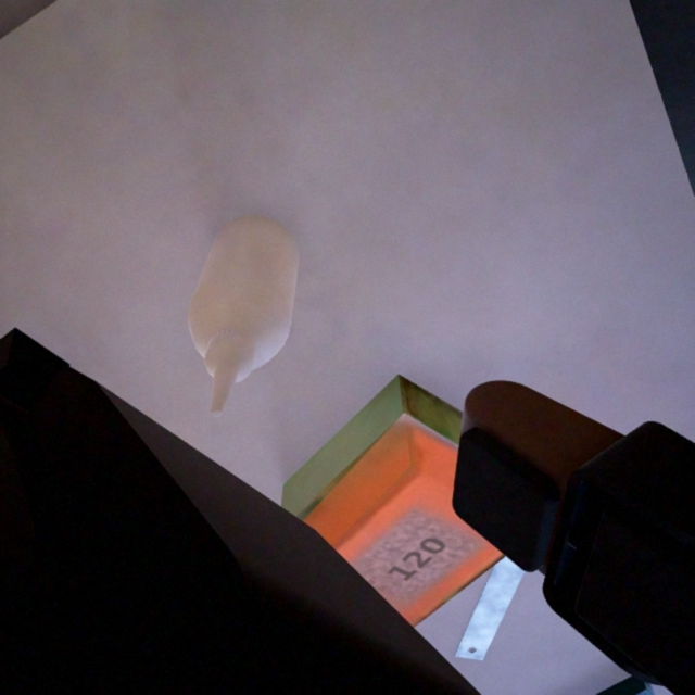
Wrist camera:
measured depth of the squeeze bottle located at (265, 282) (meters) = 0.263
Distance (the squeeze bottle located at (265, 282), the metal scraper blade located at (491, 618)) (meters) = 0.279
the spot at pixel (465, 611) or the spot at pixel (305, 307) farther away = spot at pixel (465, 611)
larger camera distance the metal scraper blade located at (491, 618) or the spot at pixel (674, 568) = metal scraper blade located at (491, 618)
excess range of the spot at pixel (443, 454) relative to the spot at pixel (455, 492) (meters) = 0.175
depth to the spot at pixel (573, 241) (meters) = 0.321
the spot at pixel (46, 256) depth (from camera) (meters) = 0.325
